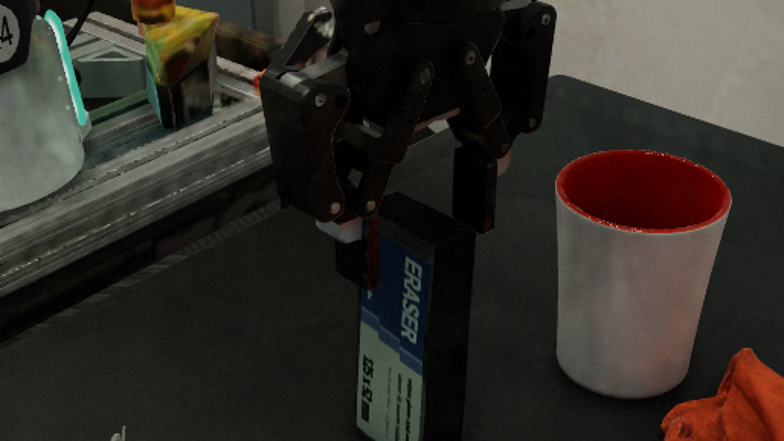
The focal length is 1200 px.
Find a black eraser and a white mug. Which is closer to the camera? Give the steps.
Black eraser: pixel (400, 347), depth: about 56.4 cm
White mug: pixel (616, 222), depth: about 67.0 cm
Compare the depths: 56.4 < 67.0
Closer to the camera: black eraser
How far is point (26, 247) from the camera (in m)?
0.759
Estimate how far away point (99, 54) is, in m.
1.000
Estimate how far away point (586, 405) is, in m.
0.641
